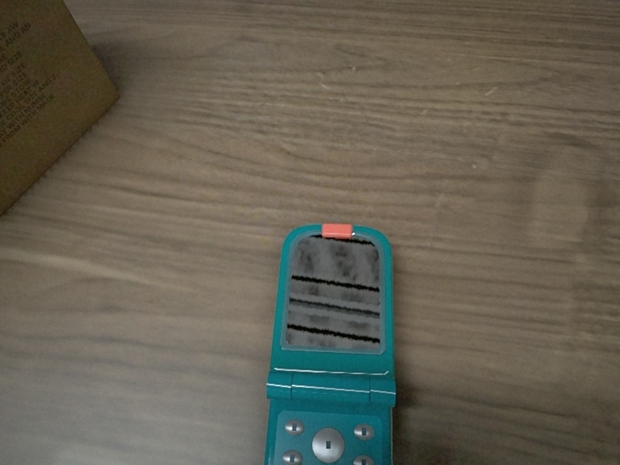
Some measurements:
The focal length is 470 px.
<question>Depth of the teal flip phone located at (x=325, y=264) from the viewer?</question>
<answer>20.9 centimetres, roughly.</answer>
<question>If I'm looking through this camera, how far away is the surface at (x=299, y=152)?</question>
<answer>26.4 centimetres from the camera.</answer>
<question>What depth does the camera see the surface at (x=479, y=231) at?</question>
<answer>About 23.8 centimetres from the camera.</answer>
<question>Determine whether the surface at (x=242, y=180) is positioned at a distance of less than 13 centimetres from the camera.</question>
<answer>No.</answer>
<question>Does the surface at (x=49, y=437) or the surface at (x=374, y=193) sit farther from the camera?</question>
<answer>The surface at (x=374, y=193) is the more distant one.</answer>
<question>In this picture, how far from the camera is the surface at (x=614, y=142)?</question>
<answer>Somewhere near 25.7 centimetres.</answer>
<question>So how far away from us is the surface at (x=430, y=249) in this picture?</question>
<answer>It's 23.5 centimetres away.</answer>
